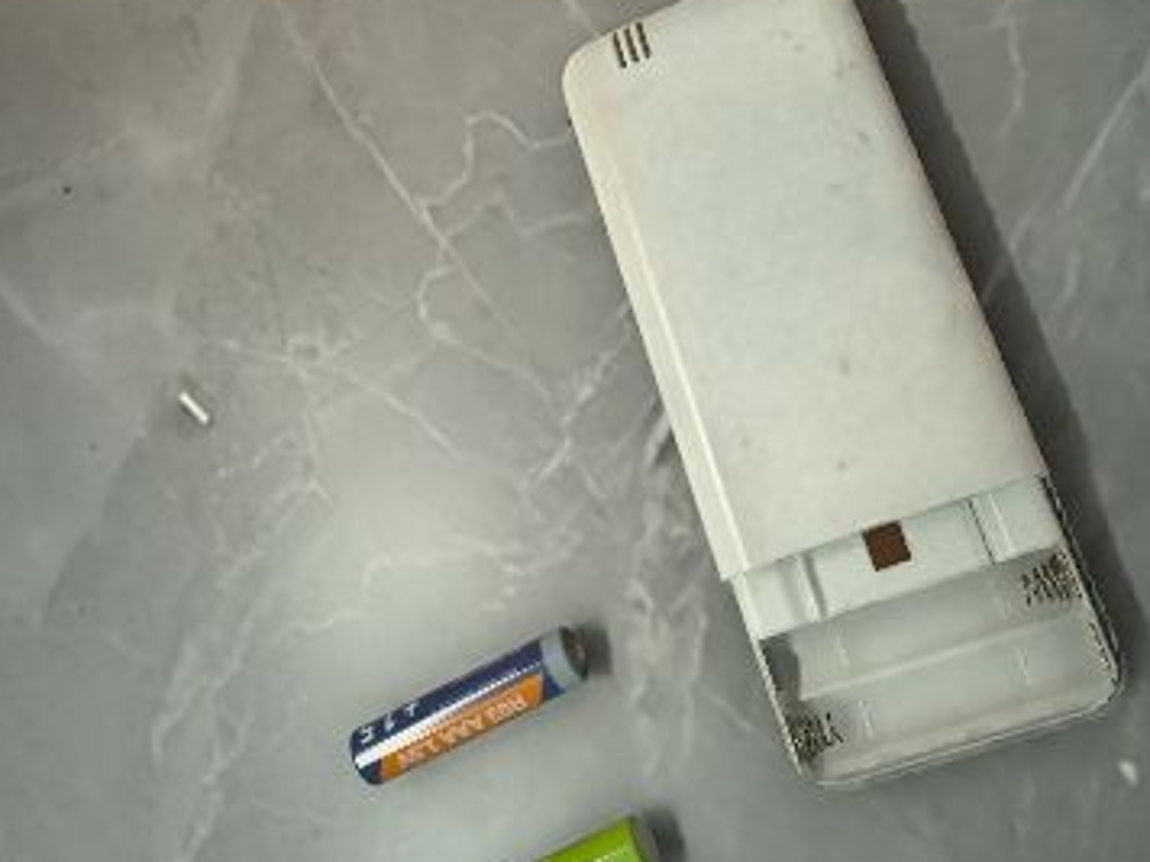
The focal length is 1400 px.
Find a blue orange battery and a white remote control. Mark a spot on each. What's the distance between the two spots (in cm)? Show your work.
Blue orange battery: pixel (428, 721), depth ≈ 23.4 cm
White remote control: pixel (857, 498), depth ≈ 21.2 cm
Difference across the image ≈ 7.9 cm
Depth difference = 23.4 - 21.2 = 2.2 cm
Total distance = √(difference across the image² + depth difference²) = √(7.9² + 2.2²) = 8.2 cm
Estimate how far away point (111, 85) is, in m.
0.302
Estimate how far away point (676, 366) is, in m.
0.227
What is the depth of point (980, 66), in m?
0.239
